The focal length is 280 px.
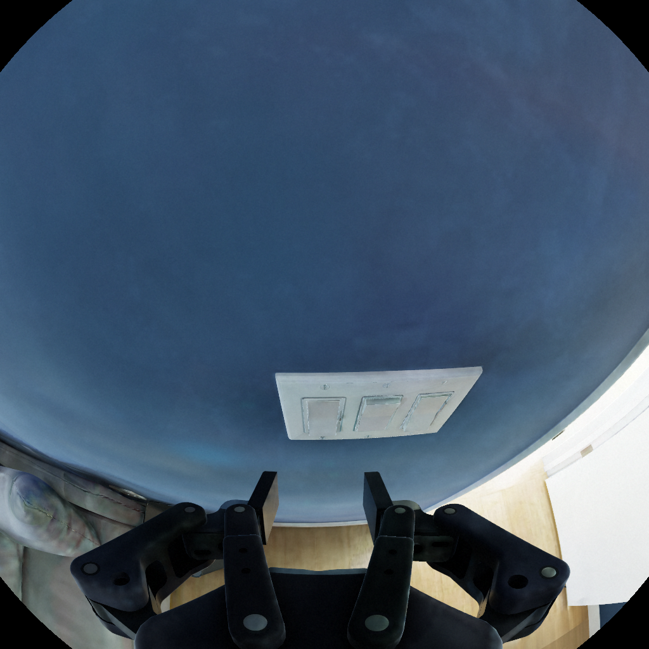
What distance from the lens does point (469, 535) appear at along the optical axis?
66 millimetres

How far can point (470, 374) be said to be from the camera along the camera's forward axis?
20.0cm

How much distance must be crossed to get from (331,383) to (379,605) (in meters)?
0.158

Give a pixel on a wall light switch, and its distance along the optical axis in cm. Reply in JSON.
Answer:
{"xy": [307, 386], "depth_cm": 19.9}

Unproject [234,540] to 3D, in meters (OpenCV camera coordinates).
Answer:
(-0.027, 0.064, 0.064)

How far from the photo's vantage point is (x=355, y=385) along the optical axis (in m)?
0.200

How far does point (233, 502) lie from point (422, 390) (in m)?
0.161

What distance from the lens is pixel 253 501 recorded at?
10.0 cm

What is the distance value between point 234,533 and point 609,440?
148.2cm

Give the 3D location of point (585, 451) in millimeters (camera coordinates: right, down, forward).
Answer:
(1278, 621, 861)

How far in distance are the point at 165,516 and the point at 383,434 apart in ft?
0.757

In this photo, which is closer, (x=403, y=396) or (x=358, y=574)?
(x=358, y=574)

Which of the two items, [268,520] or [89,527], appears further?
[89,527]

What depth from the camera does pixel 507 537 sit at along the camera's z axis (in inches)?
2.30

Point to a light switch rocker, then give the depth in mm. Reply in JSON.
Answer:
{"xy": [326, 417], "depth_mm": 231}

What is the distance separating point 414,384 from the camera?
0.664 ft

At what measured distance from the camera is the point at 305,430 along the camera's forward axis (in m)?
0.252

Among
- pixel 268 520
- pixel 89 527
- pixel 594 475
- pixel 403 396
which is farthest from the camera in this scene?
pixel 594 475

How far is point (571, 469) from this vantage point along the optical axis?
0.899 metres
